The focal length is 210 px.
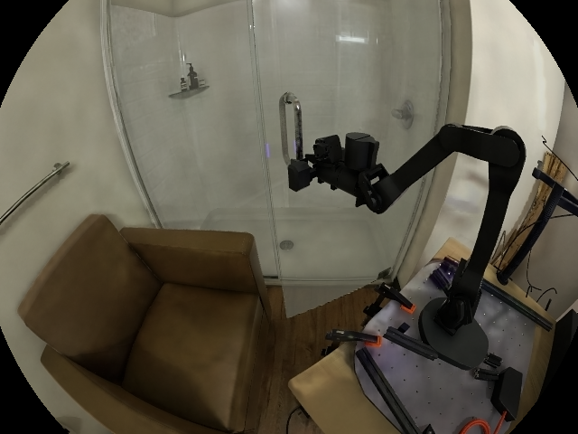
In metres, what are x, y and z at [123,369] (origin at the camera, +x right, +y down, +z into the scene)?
(-0.665, 0.610, 0.509)

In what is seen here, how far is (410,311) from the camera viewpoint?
39.8 cm

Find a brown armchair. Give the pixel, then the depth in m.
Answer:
(155, 314), 0.723 m

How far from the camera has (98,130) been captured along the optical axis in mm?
661

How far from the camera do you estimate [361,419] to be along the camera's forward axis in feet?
0.81

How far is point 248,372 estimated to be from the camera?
2.085ft

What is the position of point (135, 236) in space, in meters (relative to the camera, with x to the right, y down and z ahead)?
(-0.679, 0.086, 0.766)

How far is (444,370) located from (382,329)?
18.0 centimetres

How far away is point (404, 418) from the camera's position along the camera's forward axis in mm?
215

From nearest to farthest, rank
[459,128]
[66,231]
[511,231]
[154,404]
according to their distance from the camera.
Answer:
[459,128]
[154,404]
[66,231]
[511,231]

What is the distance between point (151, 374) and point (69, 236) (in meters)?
0.63

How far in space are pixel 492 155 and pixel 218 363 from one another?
2.825ft

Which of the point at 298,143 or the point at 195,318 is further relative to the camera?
the point at 195,318

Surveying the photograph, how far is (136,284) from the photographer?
0.72 m

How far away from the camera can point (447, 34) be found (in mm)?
447

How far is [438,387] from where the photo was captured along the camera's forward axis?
250mm

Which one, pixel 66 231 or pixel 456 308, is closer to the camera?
pixel 456 308

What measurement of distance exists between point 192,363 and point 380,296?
2.139 ft
